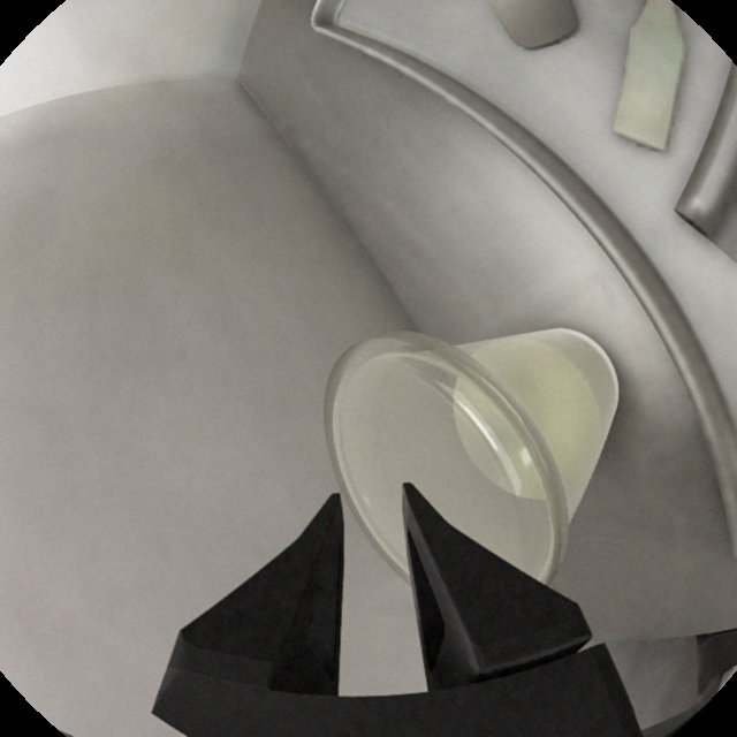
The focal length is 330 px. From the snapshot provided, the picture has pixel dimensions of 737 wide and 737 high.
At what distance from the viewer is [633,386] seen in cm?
15.2

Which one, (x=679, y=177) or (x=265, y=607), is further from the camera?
(x=679, y=177)

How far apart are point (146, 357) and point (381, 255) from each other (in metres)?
0.232

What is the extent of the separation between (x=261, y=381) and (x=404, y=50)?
12.64 inches

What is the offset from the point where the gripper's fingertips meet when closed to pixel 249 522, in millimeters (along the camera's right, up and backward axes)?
(-82, -58, -87)

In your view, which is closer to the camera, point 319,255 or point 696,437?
point 696,437

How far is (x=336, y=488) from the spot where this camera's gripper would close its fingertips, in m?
0.134

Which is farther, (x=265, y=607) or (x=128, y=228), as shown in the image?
(x=128, y=228)

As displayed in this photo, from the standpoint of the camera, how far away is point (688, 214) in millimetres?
86

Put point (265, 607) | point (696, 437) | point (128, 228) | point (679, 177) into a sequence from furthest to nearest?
point (128, 228), point (696, 437), point (679, 177), point (265, 607)

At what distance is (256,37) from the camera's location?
0.397 m

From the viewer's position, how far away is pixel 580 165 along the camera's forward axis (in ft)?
0.453

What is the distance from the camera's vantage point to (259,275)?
0.292 meters

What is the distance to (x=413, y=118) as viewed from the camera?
0.223 m

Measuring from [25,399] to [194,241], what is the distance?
215 mm

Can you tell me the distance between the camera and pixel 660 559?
0.458ft

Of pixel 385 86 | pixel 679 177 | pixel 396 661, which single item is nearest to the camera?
pixel 679 177

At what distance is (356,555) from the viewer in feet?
0.703

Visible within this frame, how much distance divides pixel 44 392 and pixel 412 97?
38.4cm

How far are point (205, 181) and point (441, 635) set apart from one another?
1.485 feet

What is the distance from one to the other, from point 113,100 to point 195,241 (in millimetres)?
497

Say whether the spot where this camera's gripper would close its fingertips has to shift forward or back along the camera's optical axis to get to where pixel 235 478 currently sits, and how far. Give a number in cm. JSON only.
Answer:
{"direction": "forward", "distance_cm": 9.7}

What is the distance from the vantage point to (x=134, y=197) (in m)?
0.270

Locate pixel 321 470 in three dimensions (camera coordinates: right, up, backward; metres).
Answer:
(-0.035, -0.076, -0.235)

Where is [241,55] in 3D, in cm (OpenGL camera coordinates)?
(-29.1, 71.4, -46.6)

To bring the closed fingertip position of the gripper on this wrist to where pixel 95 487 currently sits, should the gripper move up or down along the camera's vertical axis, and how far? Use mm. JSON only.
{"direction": "down", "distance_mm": 34}

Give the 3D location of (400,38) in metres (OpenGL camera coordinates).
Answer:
(0.029, 0.302, -0.191)
